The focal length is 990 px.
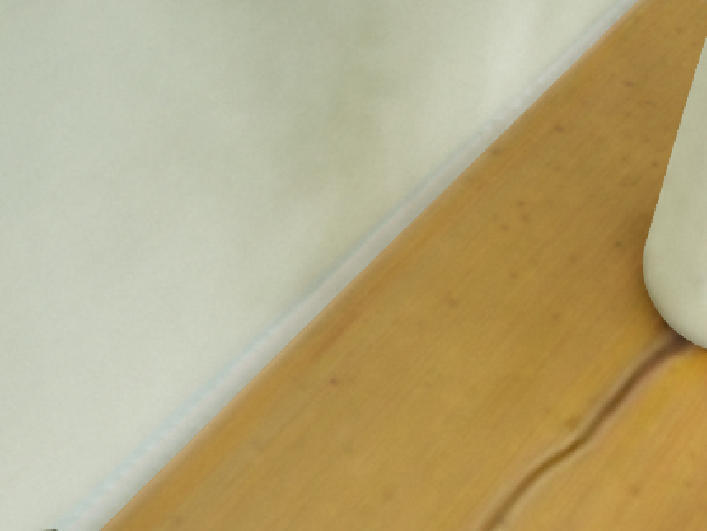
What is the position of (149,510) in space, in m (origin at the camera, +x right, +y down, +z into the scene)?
(-0.075, 0.090, 0.369)

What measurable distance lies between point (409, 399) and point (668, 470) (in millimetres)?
101

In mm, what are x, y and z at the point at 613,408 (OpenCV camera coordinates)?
(102, 56, 383)

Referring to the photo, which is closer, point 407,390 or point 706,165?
point 706,165

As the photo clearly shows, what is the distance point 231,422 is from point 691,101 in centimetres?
20.8

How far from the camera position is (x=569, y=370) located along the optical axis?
39.3cm

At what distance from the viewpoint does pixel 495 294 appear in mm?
415

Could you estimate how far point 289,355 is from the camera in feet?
1.322

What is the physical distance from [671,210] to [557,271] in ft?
0.215

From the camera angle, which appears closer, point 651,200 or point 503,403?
point 503,403

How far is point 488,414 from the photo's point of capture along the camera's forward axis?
1.260ft

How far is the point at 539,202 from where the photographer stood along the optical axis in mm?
442

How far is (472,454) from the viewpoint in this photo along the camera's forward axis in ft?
1.231

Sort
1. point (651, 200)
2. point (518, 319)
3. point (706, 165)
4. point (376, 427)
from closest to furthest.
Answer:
point (706, 165), point (376, 427), point (518, 319), point (651, 200)

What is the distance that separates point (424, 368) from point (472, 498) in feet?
0.187

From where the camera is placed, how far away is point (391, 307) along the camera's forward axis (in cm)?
41.4

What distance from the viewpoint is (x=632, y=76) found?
0.483 metres

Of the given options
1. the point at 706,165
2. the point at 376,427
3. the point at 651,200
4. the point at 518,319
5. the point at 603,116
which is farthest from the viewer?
the point at 603,116

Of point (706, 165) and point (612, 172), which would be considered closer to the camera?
point (706, 165)

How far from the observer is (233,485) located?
14.67 inches

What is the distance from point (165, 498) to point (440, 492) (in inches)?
4.00

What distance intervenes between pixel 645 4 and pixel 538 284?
0.189 meters

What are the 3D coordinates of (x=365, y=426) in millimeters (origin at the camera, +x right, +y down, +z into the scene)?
(5, 62, 384)
